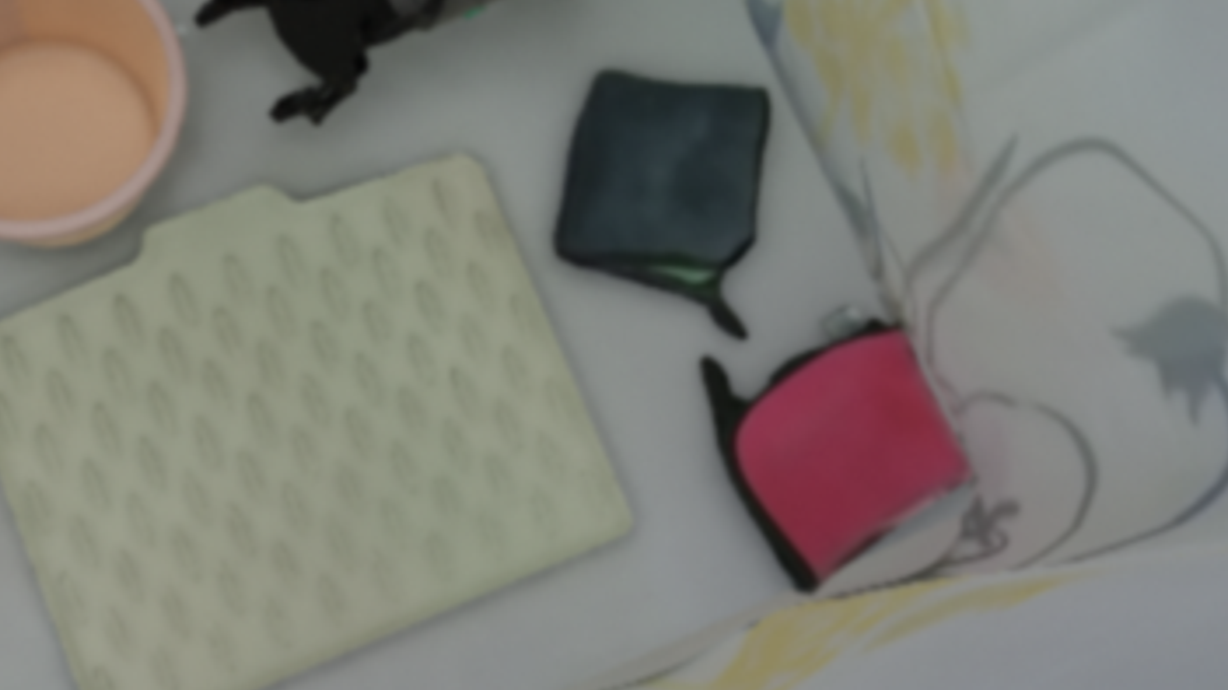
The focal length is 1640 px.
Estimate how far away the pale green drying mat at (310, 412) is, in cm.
113.8
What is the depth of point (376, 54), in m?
1.204
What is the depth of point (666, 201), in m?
1.193
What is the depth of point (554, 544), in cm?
116.0
